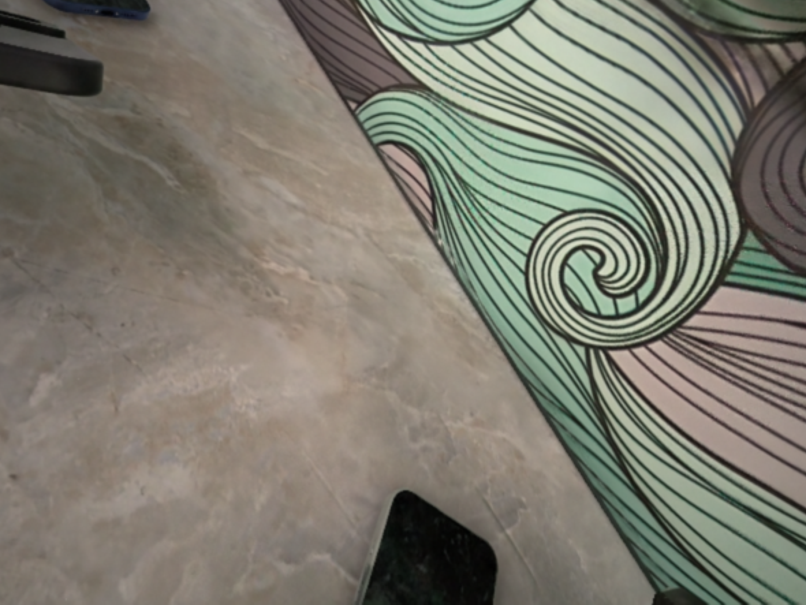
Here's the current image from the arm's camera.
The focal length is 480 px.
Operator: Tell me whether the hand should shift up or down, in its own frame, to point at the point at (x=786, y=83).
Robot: up
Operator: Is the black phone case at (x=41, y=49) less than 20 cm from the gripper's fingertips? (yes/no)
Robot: yes
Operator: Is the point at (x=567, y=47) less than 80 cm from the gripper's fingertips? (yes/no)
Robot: yes
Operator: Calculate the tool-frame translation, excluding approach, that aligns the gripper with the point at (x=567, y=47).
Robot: 14.8 cm to the right, 14.3 cm up
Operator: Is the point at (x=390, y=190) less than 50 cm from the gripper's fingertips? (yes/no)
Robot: yes
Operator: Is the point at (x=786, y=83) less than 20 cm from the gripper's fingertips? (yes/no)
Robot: no
